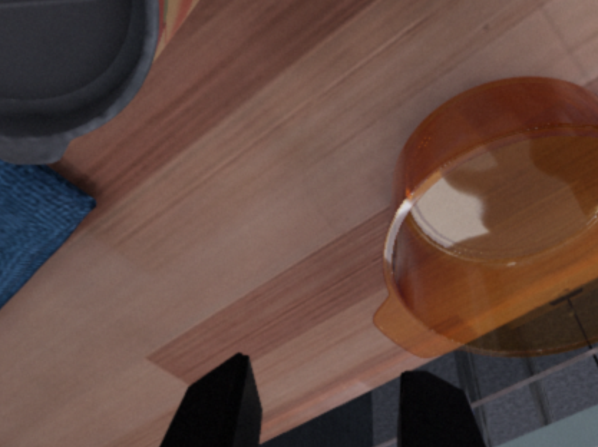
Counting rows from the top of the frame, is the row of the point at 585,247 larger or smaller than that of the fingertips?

smaller

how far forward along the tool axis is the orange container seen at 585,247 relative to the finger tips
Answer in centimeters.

~7.3 cm

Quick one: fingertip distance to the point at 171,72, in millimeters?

~101 mm

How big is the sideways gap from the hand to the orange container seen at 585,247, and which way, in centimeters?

right by 8.5 cm

